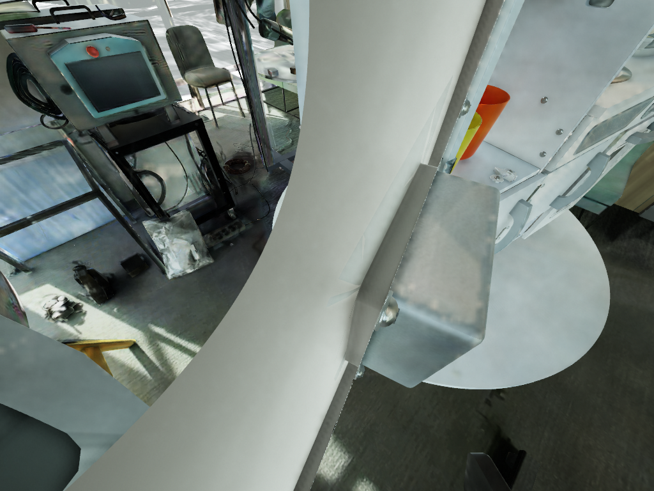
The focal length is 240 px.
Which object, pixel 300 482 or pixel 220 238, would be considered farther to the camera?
pixel 220 238

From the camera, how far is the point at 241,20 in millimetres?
1413

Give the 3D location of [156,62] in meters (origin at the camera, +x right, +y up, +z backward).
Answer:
(-0.759, 0.816, -1.085)

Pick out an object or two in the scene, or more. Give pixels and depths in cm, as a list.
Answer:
- socket strip (219, 236): 168.3 cm
- boxy equipment (86, 66): 89.5 cm
- black box (135, 262): 154.4 cm

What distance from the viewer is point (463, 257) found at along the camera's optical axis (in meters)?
0.090

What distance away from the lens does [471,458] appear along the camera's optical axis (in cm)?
8.6

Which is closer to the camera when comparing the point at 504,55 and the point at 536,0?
the point at 536,0

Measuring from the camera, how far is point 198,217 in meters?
1.622

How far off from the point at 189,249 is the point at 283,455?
68.37 inches

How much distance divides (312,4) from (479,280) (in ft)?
0.303

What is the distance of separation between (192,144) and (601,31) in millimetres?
1627

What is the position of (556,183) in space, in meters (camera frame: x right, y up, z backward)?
(0.404, 0.110, -0.428)

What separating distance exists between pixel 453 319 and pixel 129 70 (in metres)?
1.427

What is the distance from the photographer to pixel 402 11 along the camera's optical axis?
2.5 centimetres

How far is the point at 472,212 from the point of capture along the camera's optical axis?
105 millimetres

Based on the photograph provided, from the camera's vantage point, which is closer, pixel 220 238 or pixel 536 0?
pixel 536 0

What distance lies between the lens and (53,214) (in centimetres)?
99.6

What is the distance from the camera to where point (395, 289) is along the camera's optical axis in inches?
3.20
